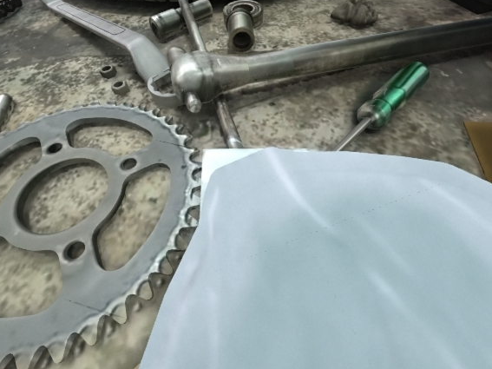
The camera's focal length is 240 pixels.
closer to camera (the silver spacer collar vs the silver ring spanner at column 155, row 62): The silver ring spanner.
the silver spacer collar_width: 31 mm.
